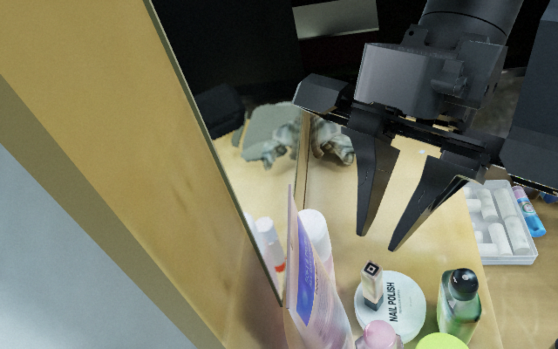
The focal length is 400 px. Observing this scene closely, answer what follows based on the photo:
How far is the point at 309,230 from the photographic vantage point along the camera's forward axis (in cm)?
28.8

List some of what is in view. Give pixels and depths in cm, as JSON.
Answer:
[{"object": "pink lotion tube", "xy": [307, 329], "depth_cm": 21.6}]

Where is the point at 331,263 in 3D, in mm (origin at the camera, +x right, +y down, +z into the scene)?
(42, 71, 317)

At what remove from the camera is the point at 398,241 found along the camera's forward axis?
0.273 meters

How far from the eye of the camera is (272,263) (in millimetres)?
298

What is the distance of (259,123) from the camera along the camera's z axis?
0.933 feet

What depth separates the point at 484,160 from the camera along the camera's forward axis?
0.247 m

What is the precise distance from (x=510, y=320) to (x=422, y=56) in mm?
378

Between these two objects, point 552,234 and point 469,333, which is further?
point 552,234

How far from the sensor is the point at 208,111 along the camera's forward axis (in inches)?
7.66

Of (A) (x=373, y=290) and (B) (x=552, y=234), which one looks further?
(B) (x=552, y=234)

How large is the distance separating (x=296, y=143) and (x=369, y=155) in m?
0.159

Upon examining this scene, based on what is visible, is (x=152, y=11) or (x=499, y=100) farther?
(x=499, y=100)

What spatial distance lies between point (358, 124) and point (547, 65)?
1.768ft

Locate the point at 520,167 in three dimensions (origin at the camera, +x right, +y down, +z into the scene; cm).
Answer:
(13.1, -0.4, 21.8)

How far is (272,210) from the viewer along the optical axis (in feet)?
1.007

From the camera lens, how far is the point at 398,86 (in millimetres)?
209

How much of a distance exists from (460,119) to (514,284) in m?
0.331
